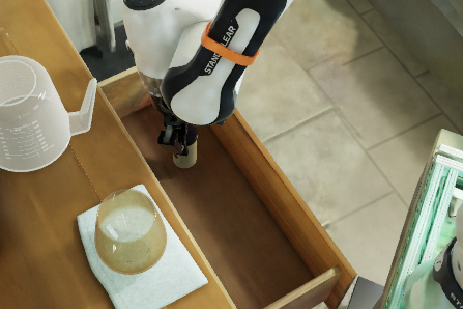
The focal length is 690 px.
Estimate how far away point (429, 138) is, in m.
2.037
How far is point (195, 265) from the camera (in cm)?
89.1
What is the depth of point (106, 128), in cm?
100.5
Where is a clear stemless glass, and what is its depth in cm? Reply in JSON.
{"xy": [122, 230], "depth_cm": 90.0}
